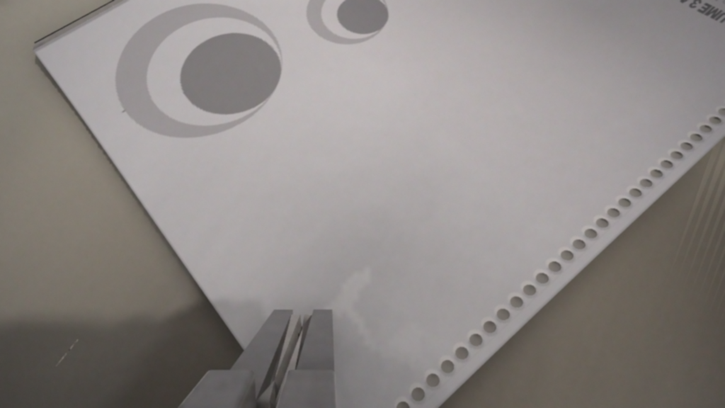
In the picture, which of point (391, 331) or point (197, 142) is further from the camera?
point (197, 142)

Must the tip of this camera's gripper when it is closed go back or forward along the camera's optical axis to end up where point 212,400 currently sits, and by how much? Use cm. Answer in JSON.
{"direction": "back", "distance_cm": 4.9}

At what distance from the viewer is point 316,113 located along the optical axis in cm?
19.4

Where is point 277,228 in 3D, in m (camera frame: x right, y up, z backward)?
(-0.031, -0.009, -0.174)

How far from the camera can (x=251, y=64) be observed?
0.204 m

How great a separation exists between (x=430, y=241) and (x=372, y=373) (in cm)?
4.9

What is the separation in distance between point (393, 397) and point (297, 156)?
9.4cm

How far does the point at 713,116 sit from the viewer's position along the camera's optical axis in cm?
18.2

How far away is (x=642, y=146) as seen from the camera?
0.179 meters

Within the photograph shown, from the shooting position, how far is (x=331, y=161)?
0.186 meters

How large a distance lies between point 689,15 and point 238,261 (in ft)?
0.712

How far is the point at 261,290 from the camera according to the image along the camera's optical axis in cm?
16.4

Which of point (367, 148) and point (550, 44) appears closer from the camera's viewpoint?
point (367, 148)

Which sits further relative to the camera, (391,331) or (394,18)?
(394,18)

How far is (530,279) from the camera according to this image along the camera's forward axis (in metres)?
0.156

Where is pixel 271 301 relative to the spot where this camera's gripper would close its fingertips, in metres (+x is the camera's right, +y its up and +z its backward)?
(-0.017, 0.000, -0.049)

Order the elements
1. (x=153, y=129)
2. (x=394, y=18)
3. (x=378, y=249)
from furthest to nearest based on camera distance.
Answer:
(x=394, y=18) → (x=153, y=129) → (x=378, y=249)

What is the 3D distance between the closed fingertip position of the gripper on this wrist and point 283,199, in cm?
7.6

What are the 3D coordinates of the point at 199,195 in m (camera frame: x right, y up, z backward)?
(-0.061, 0.003, -0.179)

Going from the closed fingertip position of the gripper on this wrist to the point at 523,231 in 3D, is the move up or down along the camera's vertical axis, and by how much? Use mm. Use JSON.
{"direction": "up", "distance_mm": 23}

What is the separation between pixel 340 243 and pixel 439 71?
8.6cm

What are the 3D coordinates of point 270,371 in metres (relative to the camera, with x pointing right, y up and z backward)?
(-0.016, -0.030, -0.085)

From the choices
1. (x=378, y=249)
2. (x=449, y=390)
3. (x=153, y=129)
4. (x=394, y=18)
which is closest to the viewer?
(x=449, y=390)

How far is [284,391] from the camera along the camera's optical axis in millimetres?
67

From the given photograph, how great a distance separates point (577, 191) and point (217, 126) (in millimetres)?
138

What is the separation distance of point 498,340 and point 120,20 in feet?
0.658

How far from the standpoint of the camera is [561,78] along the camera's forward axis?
20.0cm
